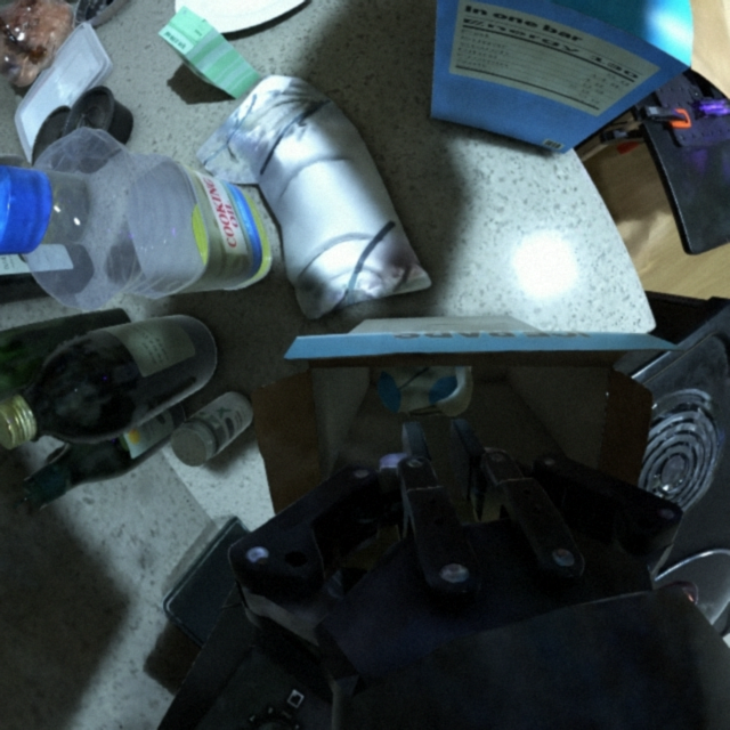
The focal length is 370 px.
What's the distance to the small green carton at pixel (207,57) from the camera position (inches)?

It's about 9.4 inches away.

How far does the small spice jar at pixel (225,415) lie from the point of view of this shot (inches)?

13.6 inches.

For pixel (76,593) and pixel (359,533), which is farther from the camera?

Pixel (76,593) sits farther back.

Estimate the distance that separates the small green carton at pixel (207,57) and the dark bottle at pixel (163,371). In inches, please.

~11.7 inches

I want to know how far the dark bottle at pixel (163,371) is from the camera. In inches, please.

Roughly 11.4 inches.

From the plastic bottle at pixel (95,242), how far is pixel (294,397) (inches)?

approx 4.8 inches

